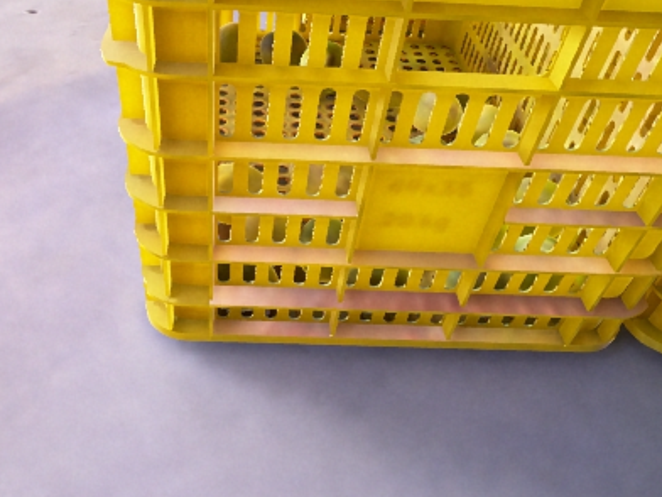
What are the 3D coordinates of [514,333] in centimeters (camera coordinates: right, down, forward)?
(12.6, 5.9, 44.2)

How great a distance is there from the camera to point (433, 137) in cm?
32.1

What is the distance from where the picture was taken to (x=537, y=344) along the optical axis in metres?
0.439

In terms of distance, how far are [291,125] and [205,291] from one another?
0.272 meters

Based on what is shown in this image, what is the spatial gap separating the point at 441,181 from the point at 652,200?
0.118 metres

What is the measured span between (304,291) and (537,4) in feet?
0.684

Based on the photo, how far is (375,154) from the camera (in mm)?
310

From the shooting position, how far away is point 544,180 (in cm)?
34.9

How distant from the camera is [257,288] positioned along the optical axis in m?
0.390

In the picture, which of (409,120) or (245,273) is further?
(245,273)

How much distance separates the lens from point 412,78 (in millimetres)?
287

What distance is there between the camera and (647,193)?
0.363 m

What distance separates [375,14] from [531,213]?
0.159m

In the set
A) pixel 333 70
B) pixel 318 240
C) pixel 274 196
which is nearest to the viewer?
pixel 333 70

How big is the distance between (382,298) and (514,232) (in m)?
0.089

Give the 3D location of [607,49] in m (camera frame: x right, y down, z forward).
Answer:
(0.126, -0.092, 0.296)

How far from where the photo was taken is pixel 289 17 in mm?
266

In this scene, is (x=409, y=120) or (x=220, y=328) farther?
(x=220, y=328)

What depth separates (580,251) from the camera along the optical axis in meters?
0.393

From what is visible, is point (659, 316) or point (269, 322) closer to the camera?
point (269, 322)

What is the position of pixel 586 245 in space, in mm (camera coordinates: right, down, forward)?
(153, -2, 390)

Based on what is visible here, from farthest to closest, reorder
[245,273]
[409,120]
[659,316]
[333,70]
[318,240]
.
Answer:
[659,316]
[245,273]
[318,240]
[409,120]
[333,70]

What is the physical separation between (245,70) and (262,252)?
12.1cm
